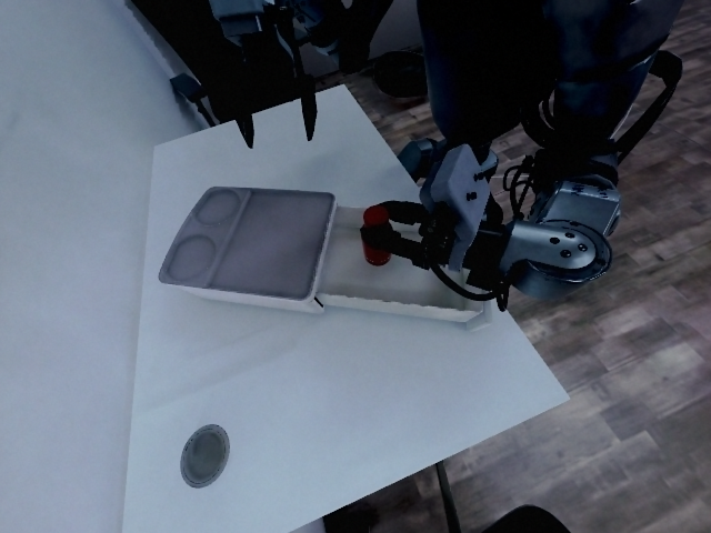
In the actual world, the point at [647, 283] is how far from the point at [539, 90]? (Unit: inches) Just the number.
57.0
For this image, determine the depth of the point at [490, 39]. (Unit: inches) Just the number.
9.1
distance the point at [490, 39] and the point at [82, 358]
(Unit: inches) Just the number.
25.9
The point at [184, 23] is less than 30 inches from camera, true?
no
